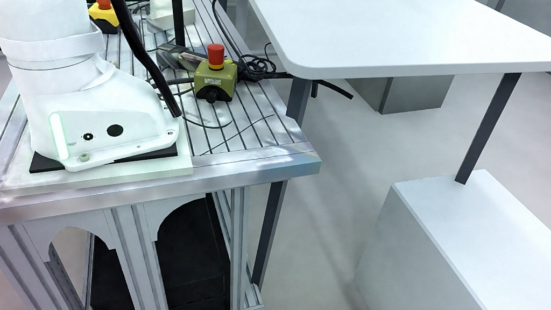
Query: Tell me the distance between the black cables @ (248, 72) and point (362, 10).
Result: About 31.1 cm.
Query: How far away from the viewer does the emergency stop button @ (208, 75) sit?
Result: About 70.8 cm.
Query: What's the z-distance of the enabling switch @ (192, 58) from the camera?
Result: About 79.5 cm.
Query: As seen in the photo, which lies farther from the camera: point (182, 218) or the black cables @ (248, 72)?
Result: Point (182, 218).
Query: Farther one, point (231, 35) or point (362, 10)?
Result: Point (231, 35).
